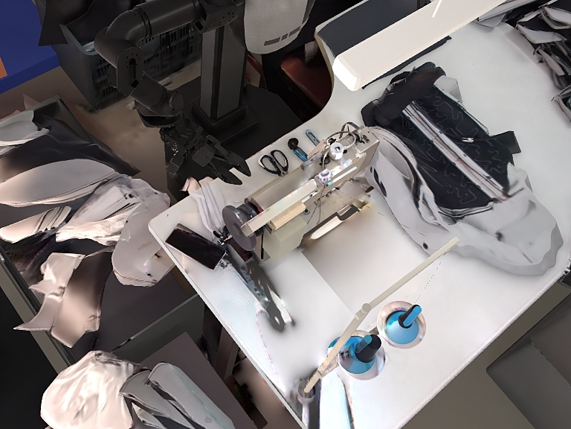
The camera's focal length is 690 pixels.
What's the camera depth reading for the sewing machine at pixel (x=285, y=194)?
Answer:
1.90 meters
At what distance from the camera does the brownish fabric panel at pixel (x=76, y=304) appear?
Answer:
2.12 meters
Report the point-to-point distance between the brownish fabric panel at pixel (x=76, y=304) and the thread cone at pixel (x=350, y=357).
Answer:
0.92 meters
